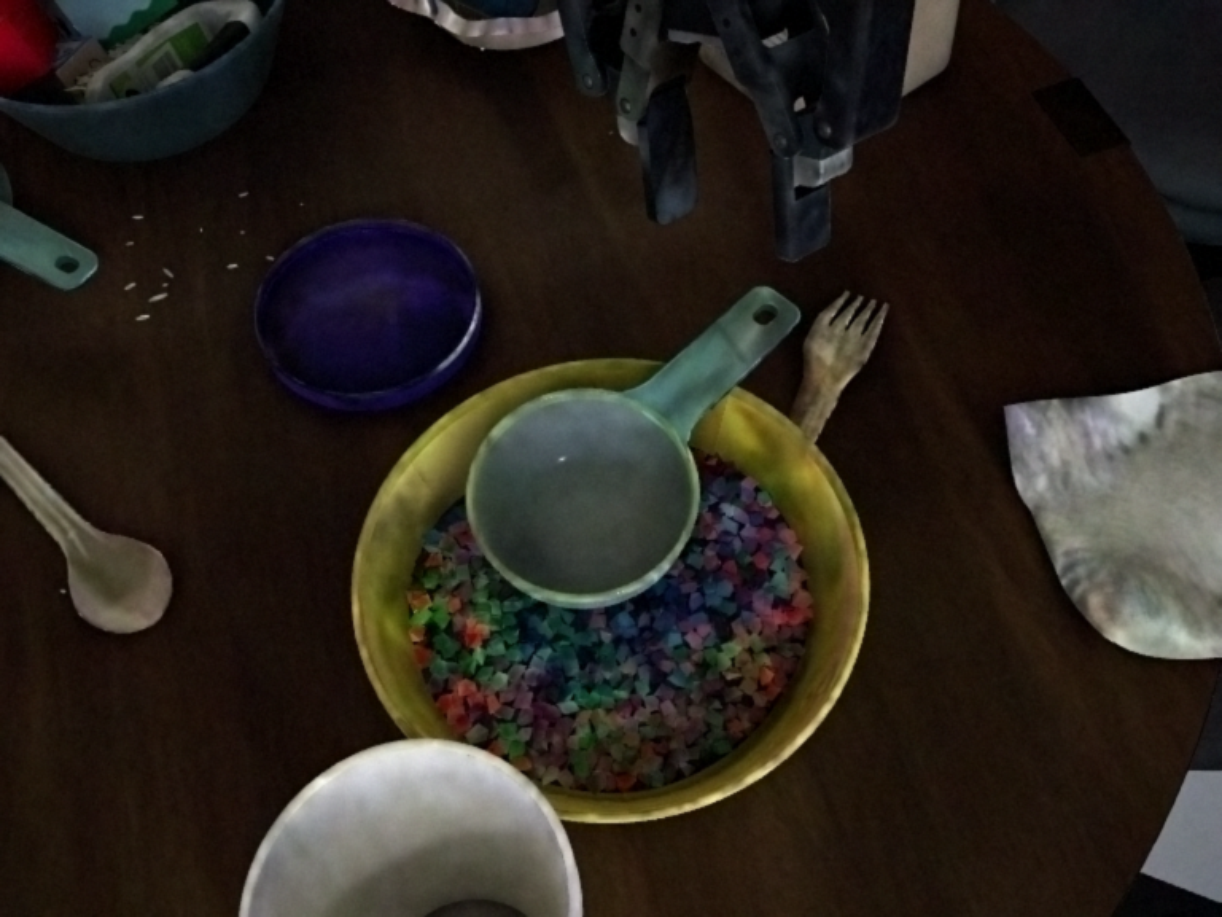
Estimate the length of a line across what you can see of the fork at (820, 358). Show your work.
Actual span: about 2.5 cm
Edge pixels: (802, 349), (854, 375)
Span in the image = sqrt((854 - 802)^2 + (375 - 349)^2) = 58 px
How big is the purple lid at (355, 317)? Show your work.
Actual span: about 10.1 cm
Edge pixels: (262, 349), (477, 277)
Span in the image = sqrt((477 - 262)^2 + (349 - 277)^2) = 227 px
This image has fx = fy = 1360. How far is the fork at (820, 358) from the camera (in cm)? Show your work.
Depth = focal length * actual span / span in the image = 1360 * 2.5 / 58 = 58.6 cm
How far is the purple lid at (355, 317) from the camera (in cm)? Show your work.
Depth = focal length * actual span / span in the image = 1360 * 10.1 / 227 = 60.5 cm
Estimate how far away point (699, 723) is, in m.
0.468
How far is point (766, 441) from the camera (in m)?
0.501
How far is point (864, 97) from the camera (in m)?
0.401
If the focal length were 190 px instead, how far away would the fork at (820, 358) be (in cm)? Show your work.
Depth = focal length * actual span / span in the image = 190 * 2.5 / 58 = 8.2 cm
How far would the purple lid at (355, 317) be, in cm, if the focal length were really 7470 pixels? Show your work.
Depth = focal length * actual span / span in the image = 7470 * 10.1 / 227 = 332.4 cm
